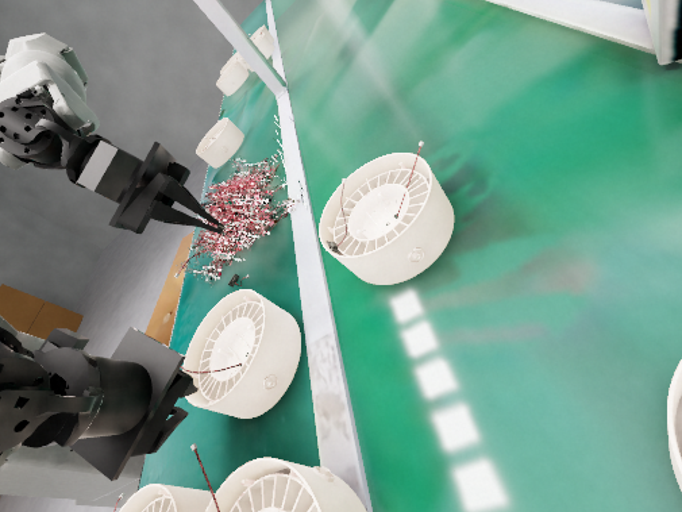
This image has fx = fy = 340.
farthest of the spot at pixel [381, 170] and the spot at pixel [434, 257] - The spot at pixel [381, 170]
camera depth of the white housing @ [242, 351] - 419 millimetres
depth separation the spot at pixel [95, 360] to the spot at pixel [124, 507] - 106 millimetres
distance camera to the spot at pixel [444, 243] - 356 millimetres
depth at the spot at pixel [134, 201] - 350 millimetres
depth reading for the spot at pixel [403, 277] - 361 millimetres
line length the white housing @ [242, 351] to the spot at pixel [403, 277] - 223 millimetres
